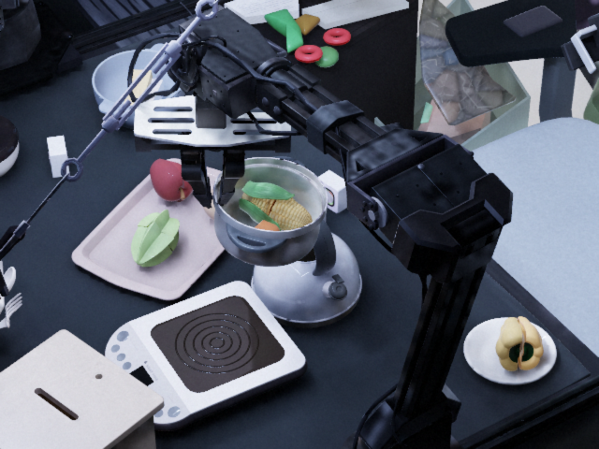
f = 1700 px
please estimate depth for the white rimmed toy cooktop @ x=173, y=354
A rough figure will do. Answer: It's about 1.8m away.
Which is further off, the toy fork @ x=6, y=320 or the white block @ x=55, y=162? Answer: The white block is further.
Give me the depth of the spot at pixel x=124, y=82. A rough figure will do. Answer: 2.2m, roughly.
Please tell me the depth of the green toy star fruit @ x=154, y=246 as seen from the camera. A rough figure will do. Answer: About 1.9m.
